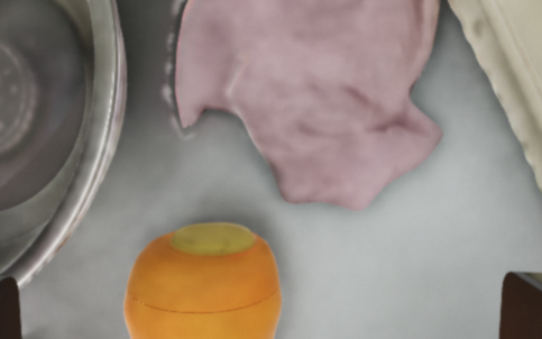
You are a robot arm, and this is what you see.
Question: Could you estimate how far the pink cloth located at 358,7 is from the camera? Tell me briefly.
Answer: Its depth is about 27.0 cm.

Question: Could you estimate how far the point at 336,254 is from the camera? Tell me briefly.
Answer: Its depth is about 30.3 cm.

Question: Could you estimate how far the point at 198,51 is from the camera? Tell me briefly.
Answer: Its depth is about 31.2 cm.

